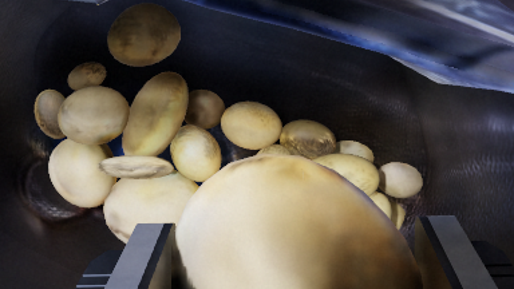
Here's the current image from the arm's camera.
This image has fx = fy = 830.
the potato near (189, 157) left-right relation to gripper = left
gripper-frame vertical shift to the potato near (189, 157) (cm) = 9.1 down
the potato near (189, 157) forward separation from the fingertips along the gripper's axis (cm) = 38.5
